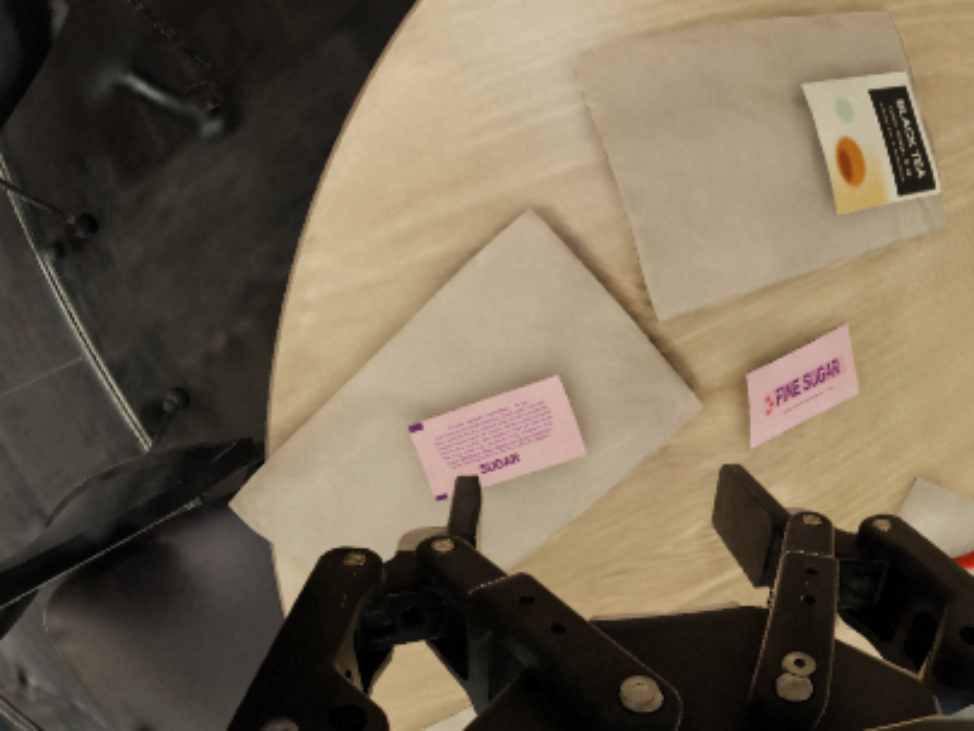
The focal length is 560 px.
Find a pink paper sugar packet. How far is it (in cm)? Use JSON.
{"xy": [544, 429], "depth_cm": 20.8}
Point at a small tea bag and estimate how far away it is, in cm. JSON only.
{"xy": [876, 133], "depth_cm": 17.4}
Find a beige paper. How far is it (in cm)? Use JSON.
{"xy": [725, 131], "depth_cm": 18.3}
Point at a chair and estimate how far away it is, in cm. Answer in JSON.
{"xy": [183, 636], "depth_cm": 53.9}
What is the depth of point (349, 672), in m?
0.09
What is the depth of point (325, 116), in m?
0.84
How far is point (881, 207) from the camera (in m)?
0.18
